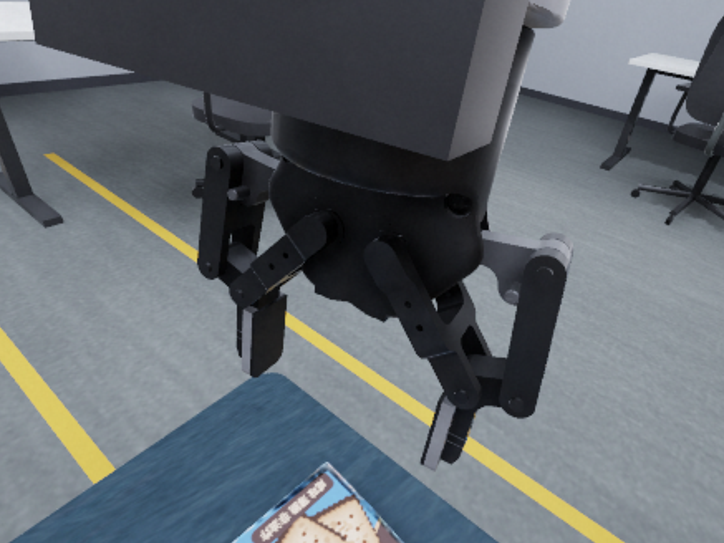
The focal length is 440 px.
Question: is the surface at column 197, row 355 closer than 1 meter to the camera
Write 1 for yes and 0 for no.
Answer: 0

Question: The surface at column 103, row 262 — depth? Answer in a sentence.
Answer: It's about 1.79 meters away.

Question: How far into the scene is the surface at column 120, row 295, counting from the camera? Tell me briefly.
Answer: Looks like 1.64 meters.

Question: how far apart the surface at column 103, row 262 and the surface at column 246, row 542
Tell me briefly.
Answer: 1.78 meters

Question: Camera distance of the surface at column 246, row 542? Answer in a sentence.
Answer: The camera is 0.28 meters from the surface at column 246, row 542.

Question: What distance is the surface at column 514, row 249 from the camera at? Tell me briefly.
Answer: Around 0.13 meters.

